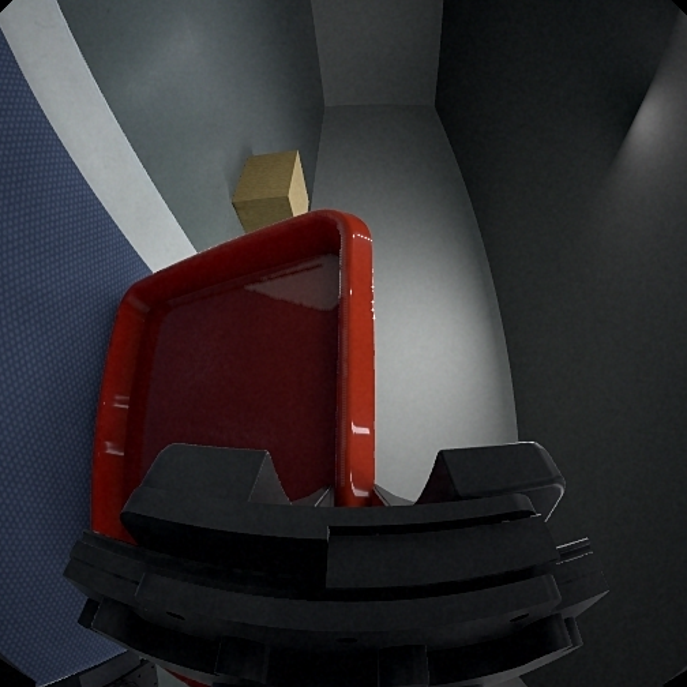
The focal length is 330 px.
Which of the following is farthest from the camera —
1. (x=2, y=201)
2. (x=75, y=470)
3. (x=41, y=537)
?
(x=75, y=470)

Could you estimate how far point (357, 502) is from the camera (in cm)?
13.2

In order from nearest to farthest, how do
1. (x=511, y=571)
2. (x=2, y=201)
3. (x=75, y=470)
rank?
(x=511, y=571)
(x=2, y=201)
(x=75, y=470)

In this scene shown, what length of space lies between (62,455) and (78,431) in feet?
0.10

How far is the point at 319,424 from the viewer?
177 millimetres

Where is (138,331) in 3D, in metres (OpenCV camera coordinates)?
(-0.202, -0.012, 0.280)

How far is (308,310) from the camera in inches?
8.03

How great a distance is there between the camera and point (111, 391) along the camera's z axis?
0.25 metres

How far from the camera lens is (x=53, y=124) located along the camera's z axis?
0.17 meters

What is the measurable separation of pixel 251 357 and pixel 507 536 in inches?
7.74

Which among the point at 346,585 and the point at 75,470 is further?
the point at 75,470

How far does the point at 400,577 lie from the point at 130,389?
1.025 feet

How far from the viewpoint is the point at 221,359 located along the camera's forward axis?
22.3 centimetres

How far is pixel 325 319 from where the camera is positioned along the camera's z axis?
0.20m

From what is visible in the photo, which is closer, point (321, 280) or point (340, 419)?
point (340, 419)

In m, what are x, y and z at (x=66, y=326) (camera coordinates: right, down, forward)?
(-0.232, -0.015, 0.206)

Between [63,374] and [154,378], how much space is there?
84mm

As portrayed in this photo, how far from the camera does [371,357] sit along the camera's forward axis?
0.16 metres

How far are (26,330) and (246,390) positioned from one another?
0.18 m

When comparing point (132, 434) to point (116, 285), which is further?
point (116, 285)

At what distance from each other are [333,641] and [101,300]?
0.33 m

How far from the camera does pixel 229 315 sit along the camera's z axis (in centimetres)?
23.3

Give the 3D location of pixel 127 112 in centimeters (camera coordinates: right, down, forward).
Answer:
(-96.0, -103.0, 98.3)
